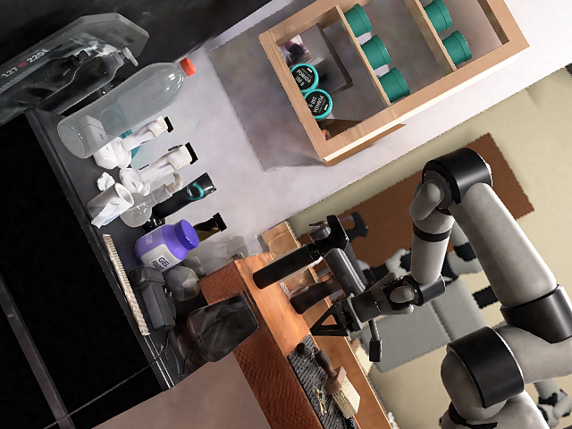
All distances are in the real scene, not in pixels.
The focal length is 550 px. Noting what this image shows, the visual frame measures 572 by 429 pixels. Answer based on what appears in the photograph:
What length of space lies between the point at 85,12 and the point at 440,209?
786 millimetres

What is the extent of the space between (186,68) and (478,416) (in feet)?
2.641

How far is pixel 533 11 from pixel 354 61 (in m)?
0.432

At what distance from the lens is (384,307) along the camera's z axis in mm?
1097

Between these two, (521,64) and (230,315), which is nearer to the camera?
(230,315)

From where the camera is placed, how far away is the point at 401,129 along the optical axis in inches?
54.04

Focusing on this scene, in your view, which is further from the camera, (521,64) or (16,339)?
(521,64)

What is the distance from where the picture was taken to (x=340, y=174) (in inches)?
55.40

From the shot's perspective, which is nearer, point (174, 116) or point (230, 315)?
point (230, 315)

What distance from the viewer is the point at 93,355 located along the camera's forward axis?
1.059 meters

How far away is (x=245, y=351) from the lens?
3.737ft

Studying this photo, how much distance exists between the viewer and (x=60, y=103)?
3.742 ft

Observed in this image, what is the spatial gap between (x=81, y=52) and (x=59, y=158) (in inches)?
8.37

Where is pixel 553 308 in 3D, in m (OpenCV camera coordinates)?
(0.349, 0.123, 0.718)

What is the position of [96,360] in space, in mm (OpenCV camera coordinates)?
(-365, 281, 1058)

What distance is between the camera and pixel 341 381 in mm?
1232

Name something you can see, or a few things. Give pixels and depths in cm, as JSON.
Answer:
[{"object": "clear water bottle", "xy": [108, 125], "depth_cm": 111.1}, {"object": "cream neck brush", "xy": [345, 390], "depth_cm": 123.5}]

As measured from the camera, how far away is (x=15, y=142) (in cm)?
108.8
